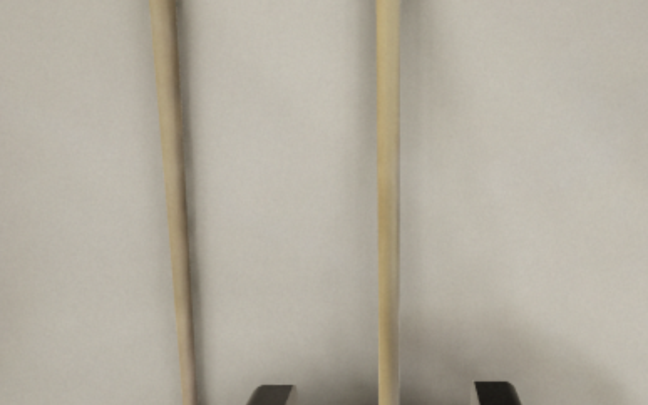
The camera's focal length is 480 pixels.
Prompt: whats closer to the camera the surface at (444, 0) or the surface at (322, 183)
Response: The surface at (444, 0).

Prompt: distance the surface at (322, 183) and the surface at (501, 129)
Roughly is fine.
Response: 0.05 m.

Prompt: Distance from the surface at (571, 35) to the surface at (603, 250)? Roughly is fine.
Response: 0.06 m.

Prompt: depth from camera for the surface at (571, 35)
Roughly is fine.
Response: 0.10 m.

